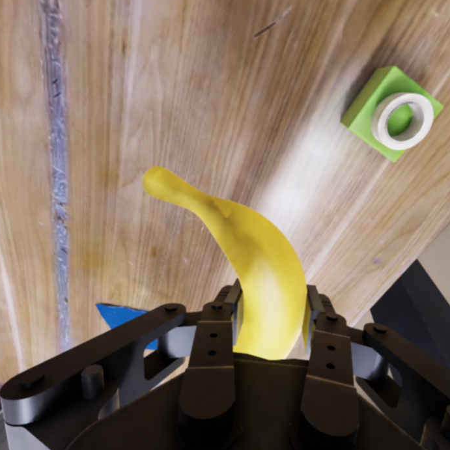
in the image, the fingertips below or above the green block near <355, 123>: below
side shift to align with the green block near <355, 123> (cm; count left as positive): -6.5
